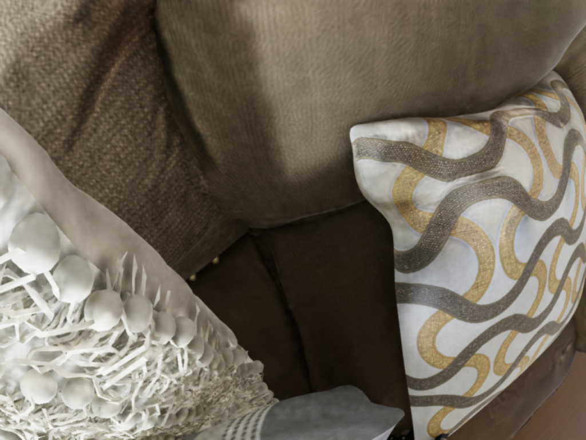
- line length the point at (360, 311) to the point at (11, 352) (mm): 403
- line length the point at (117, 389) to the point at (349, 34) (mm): 247
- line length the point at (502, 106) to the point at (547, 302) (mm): 255
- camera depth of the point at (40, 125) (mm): 129
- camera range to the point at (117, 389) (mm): 118
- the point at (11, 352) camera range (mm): 67
